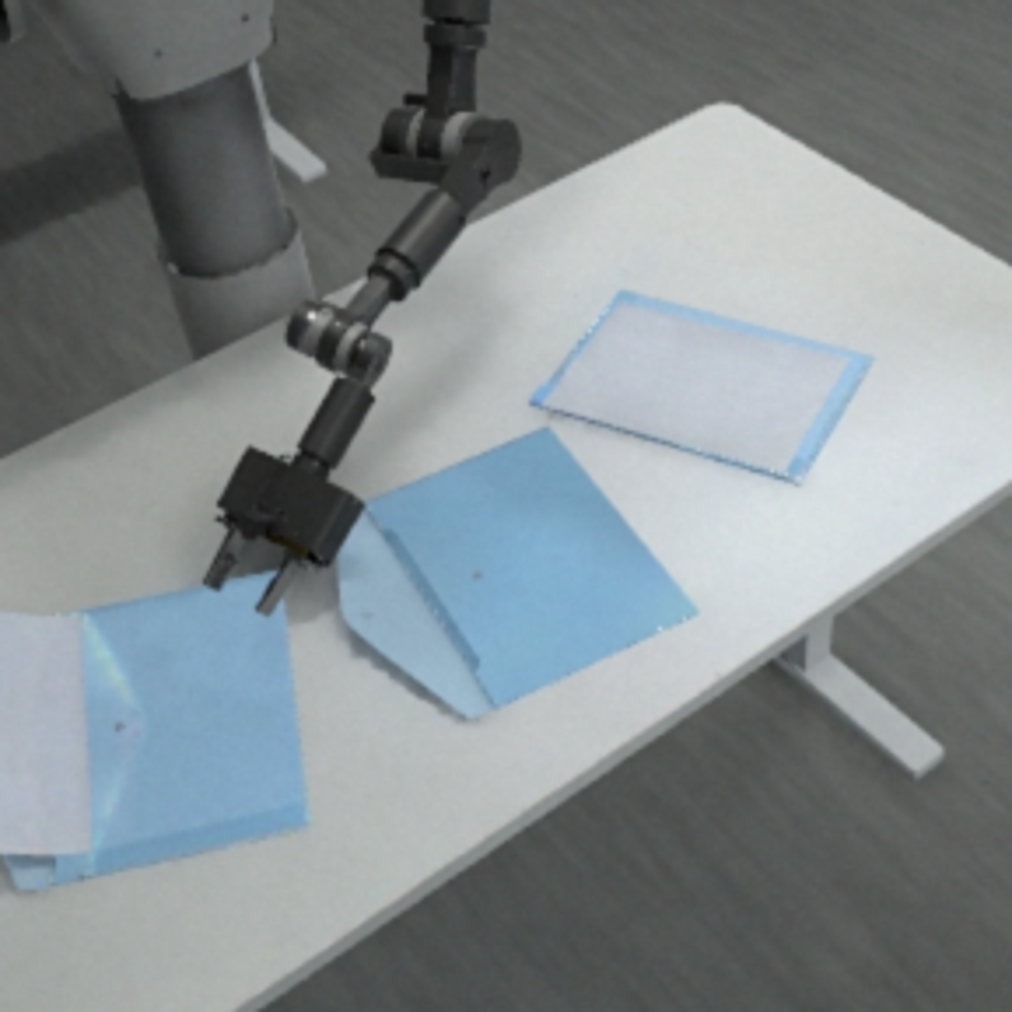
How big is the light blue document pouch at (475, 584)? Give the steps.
Real size: about 31.3 cm
Opposite edges: (363, 637), (622, 516)
Size in the image = sqrt((622 - 363)^2 + (637 - 516)^2) = 286 px
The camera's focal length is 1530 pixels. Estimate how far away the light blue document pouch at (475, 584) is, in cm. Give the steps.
Depth = focal length * real size / size in the image = 1530 * 31.3 / 286 = 167.4 cm
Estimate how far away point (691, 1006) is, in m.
2.12
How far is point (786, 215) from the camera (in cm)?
200.8
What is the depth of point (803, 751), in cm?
238.3
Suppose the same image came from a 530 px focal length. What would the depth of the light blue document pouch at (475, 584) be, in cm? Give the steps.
Depth = focal length * real size / size in the image = 530 * 31.3 / 286 = 58.0 cm
